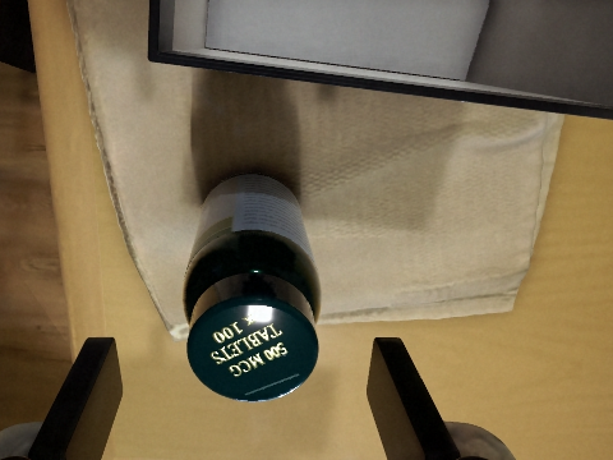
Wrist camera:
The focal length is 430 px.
Determine if the end effector, advanced 0.24 m along its pointing direction, would still be short of pixel 104,10. Answer: no
Along the gripper's pointing direction, would pixel 319,429 lie beyond a 0.05 m advance? Answer: yes
In the wrist camera image, what side-to-side and up-down translation aligns the tool tip with pixel 319,429, in metres? Answer: right by 0.05 m / down by 0.16 m
how far left or right do the fingers have to go to be in line with pixel 164,283
Measure in metres. Answer: left by 0.04 m
